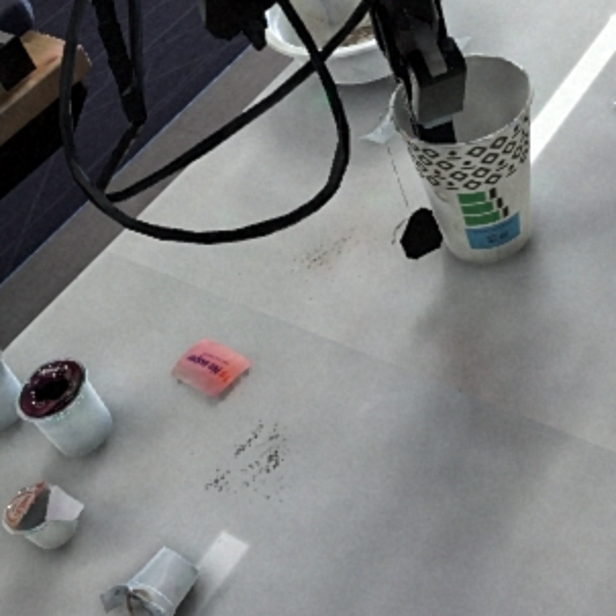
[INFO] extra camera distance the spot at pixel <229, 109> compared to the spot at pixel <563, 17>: 60.9 inches
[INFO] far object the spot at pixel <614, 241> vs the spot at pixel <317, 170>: the spot at pixel <317, 170>
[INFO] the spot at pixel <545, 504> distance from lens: 21.3 inches
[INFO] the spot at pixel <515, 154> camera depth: 23.5 inches
